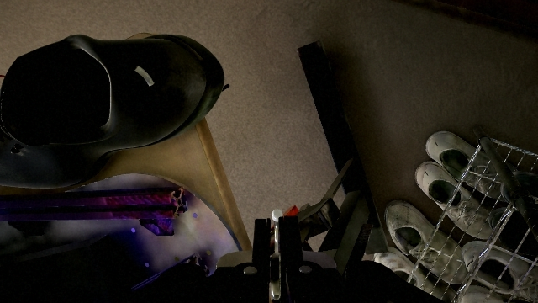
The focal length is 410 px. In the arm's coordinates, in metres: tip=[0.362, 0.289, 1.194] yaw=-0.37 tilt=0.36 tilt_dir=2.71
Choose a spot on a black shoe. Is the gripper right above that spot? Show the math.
Black shoe: at (80, 107)
Where the gripper would land: (402, 73)
Gap right in the image ≈ -0.249 m
Gap up in the image ≈ 0.022 m (measured parallel to the ground, though from here the point appears below the landing spot)
Image right, in the arm's axes = (cos(yaw), sin(yaw)) = (cos(-0.37), sin(-0.37)) = (0.932, -0.362)
Image up, in the arm's axes = (-sin(yaw), cos(yaw)) = (0.362, 0.932)
Move = gap right × image right + gap up × image up = -0.249 × (0.932, -0.362) + 0.022 × (0.362, 0.932) = (-0.224, 0.111) m
Target = tip + move = (0.362, 0.289) + (-0.224, 0.111) = (0.138, 0.400) m
Length of the move = √((-0.224)² + 0.111²) = 0.250 m
Lined up (within 0.02 m)? 0.250 ≥ 0.02, so no
